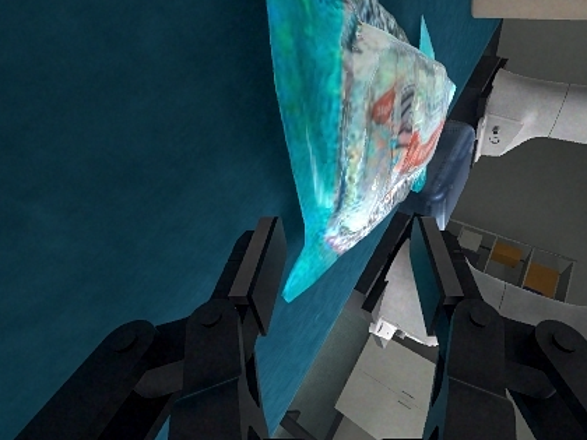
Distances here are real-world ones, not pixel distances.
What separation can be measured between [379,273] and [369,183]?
0.844ft

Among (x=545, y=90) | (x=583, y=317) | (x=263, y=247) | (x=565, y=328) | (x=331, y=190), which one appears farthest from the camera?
(x=545, y=90)

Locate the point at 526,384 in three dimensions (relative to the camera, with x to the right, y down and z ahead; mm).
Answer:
(60, 42, 64)

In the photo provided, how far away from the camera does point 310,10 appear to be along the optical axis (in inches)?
4.51

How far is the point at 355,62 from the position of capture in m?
0.121

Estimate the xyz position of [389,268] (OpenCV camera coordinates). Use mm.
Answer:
(137, 68, 382)

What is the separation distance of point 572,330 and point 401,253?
13.08 inches

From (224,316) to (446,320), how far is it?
5.9 cm

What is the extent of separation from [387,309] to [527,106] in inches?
20.39

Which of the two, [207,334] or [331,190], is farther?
[331,190]

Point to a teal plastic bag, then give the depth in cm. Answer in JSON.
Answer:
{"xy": [394, 112], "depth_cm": 14.1}

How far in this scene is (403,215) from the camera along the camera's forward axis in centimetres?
41.2

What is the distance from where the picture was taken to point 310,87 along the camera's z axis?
0.125 m

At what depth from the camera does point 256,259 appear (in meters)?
0.095

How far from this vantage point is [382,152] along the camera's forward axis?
14.8cm

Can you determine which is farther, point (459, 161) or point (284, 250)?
point (459, 161)

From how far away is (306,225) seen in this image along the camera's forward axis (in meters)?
0.157

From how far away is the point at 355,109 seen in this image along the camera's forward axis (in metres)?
0.130
